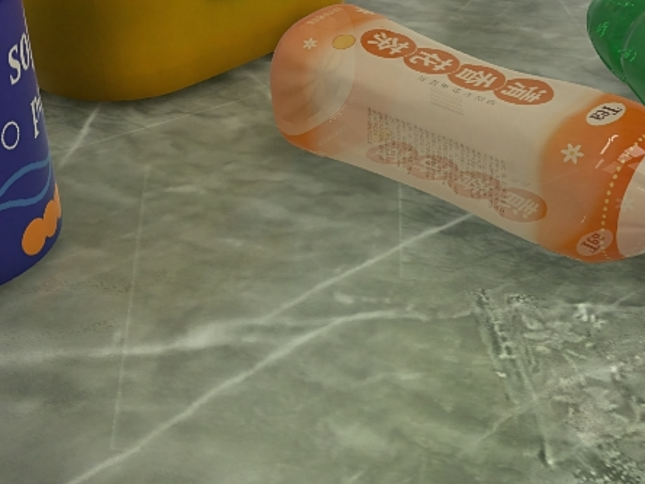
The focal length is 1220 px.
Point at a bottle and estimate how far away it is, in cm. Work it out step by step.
Position in the image: (323, 69)
Endpoints: (470, 212), (520, 72)
Size in pixels = √((520 - 470)² + (212 - 72)²) = 149 px
True size ≈ 6.0 cm
Distance from the camera = focal length · true size / size in pixels = 1220 · 6.0 / 149 = 49.1 cm
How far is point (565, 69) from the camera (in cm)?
62.7
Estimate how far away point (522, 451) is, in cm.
39.3
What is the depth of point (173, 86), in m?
0.59
